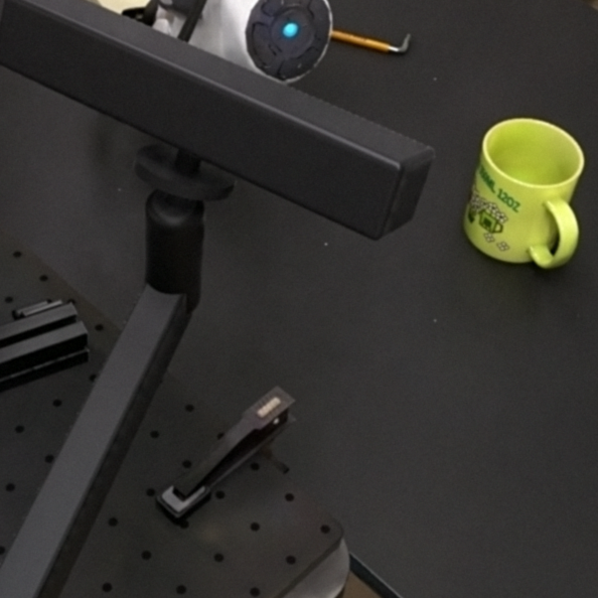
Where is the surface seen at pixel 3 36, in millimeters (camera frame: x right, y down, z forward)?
(-115, -102, 473)

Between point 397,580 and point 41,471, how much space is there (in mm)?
276

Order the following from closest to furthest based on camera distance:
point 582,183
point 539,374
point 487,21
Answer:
1. point 539,374
2. point 582,183
3. point 487,21

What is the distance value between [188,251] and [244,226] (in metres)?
0.61

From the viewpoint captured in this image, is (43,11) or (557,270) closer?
(43,11)

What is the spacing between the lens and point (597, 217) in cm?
114.1

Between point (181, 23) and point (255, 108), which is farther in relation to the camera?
point (181, 23)

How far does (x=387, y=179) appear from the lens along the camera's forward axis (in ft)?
1.37

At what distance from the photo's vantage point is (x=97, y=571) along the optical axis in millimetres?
719

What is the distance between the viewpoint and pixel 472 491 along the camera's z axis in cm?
93.8

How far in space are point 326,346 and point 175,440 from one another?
10.13 inches

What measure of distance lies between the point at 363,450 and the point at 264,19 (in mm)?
335

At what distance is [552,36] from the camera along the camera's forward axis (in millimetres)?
1314

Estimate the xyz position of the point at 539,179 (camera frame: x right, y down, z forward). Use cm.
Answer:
(21.6, -10.8, 111.5)

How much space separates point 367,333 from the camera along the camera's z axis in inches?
40.44

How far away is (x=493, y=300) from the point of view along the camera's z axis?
106.4cm

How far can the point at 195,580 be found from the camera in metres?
0.72

